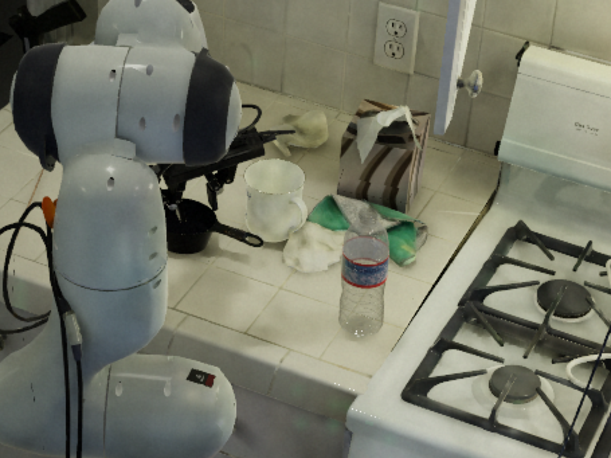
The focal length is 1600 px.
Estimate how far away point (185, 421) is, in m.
1.62
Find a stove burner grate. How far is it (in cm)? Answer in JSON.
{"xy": [587, 254], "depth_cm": 241.3}
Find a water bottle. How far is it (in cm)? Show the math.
Pixel: (363, 301)
Edges: (341, 272), (387, 274)
Span in the image = √((387 - 341)² + (274 - 272)²) = 46 px
Actual span ≈ 6.3 cm
Depth = focal length × actual span / span in the image = 1600 × 6.3 / 46 = 219.1 cm
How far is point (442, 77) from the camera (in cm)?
176.4
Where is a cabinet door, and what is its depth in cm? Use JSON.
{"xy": [457, 51], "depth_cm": 175.1}
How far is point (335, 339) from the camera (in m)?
2.20
